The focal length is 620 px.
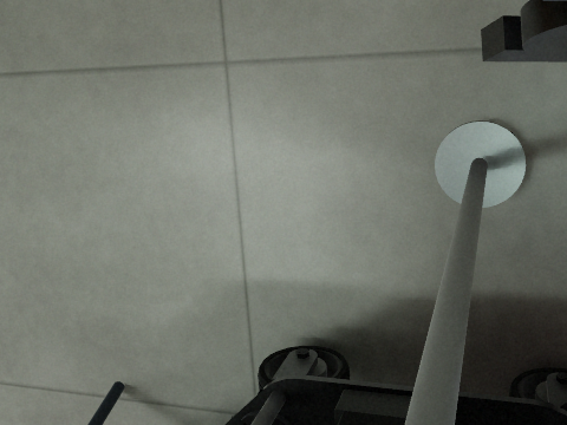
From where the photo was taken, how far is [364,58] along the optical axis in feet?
2.834

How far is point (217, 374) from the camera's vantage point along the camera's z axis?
109.1cm

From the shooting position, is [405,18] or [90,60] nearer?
[405,18]

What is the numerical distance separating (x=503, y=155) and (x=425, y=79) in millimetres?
147

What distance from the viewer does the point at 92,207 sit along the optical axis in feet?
3.551

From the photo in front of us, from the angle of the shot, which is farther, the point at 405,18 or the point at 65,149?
the point at 65,149

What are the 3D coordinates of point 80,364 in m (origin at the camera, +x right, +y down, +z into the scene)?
(-0.381, 0.286, 1.188)

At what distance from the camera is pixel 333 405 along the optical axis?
0.748m

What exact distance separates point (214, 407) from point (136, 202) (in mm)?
390

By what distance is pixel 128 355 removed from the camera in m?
1.145

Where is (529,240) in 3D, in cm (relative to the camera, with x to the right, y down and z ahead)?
(34.3, 3.9, 85.5)

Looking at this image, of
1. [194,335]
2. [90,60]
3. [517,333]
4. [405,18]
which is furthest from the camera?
[194,335]

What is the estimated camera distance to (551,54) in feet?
0.207

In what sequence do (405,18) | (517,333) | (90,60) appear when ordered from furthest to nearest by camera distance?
(90,60), (517,333), (405,18)

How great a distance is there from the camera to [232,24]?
91.4 cm

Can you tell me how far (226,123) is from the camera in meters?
0.959

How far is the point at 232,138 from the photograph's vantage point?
37.89 inches

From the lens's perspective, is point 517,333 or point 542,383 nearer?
point 542,383

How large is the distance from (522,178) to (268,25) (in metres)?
0.416

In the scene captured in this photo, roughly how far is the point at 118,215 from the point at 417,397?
2.802 feet

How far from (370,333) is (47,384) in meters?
0.664

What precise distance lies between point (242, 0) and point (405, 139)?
1.013 ft

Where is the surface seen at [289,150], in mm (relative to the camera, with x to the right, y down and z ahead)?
(10, -93, 936)
